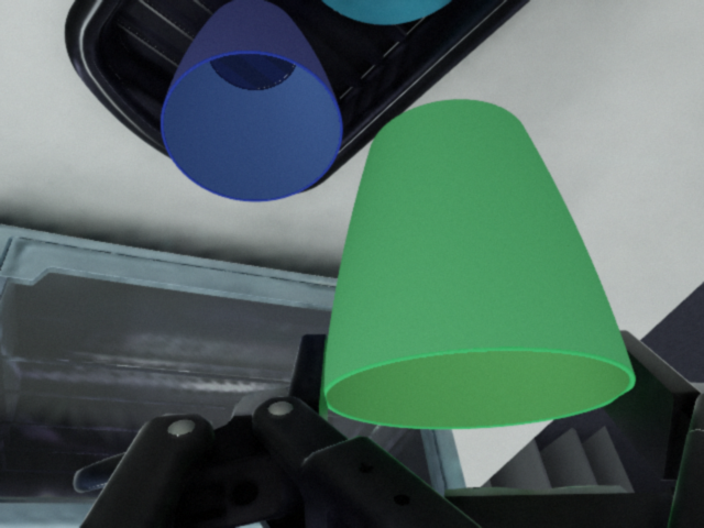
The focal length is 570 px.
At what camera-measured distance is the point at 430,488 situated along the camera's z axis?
0.084 metres

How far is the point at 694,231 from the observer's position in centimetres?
46.4

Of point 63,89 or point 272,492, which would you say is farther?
point 63,89

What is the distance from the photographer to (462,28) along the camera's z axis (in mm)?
283

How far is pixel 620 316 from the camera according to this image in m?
0.545

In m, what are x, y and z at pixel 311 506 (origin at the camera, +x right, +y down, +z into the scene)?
(-0.007, 0.040, 0.094)

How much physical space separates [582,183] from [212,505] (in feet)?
1.215

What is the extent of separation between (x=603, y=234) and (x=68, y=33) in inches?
15.29

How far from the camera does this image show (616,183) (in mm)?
412

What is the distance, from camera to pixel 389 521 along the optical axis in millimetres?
78

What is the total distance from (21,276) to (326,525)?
11.43 inches

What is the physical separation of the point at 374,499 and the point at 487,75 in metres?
0.300

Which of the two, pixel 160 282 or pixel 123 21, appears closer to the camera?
pixel 123 21

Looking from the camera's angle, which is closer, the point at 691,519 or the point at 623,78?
the point at 691,519

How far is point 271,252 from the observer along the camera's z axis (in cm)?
42.3

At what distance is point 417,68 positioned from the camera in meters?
0.297

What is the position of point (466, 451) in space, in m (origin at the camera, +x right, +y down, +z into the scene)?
(0.149, 0.243, 0.742)
